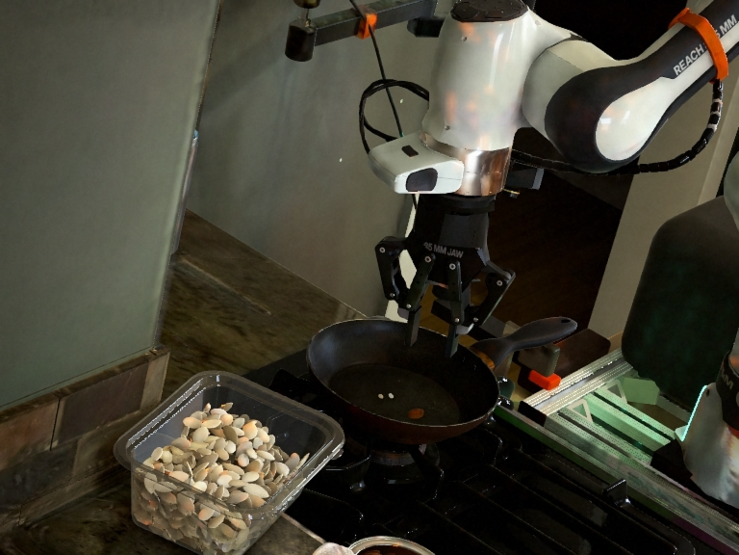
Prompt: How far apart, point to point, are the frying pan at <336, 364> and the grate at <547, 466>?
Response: 0.8 feet

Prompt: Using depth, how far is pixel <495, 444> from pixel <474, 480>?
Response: 0.2 feet

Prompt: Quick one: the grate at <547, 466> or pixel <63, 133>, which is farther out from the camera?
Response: The grate at <547, 466>

